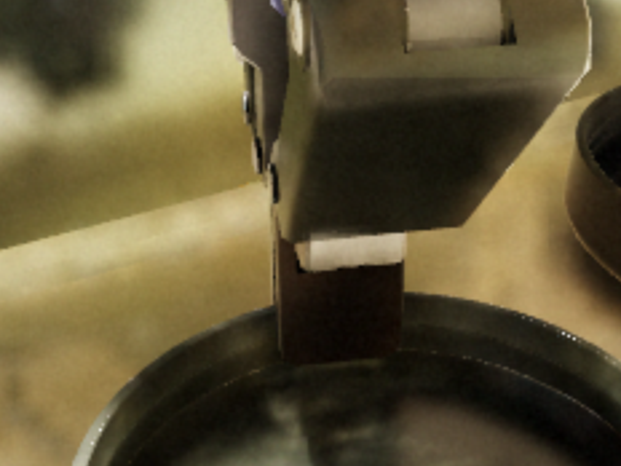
Operator: Which object, pixel 46,73 or pixel 373,424, has more distance to the camera?
Robot: For pixel 46,73 versus pixel 373,424, the deeper object is pixel 46,73.
Operator: Estimate how far from the lens pixel 183,153 is.
Robot: The depth at pixel 183,153 is 26.2 cm.
Operator: Give the depth of pixel 357,386 relative to the camera.
Robot: The range from the camera to pixel 357,386 is 20.0 cm.
Operator: how far between pixel 480,36 and pixel 373,424
Robot: Pixel 480,36 and pixel 373,424 are 10.5 cm apart.
Operator: Please determine how far apart pixel 357,386 and pixel 461,352 are.
Robot: The vector from pixel 357,386 to pixel 461,352 has a length of 2.0 cm.
Operator: Which of these two is further from the camera: pixel 480,36, pixel 461,352?
Robot: Measured from the camera, the farther of pixel 480,36 and pixel 461,352 is pixel 461,352.
Operator: Give me the direct distance from pixel 183,153 to pixel 191,20.
Robot: Taking depth into account, pixel 183,153 and pixel 191,20 are 3.4 cm apart.
Operator: What's the range from the camera to pixel 191,20?
Robot: Seen from the camera, pixel 191,20 lies at a depth of 24.4 cm.
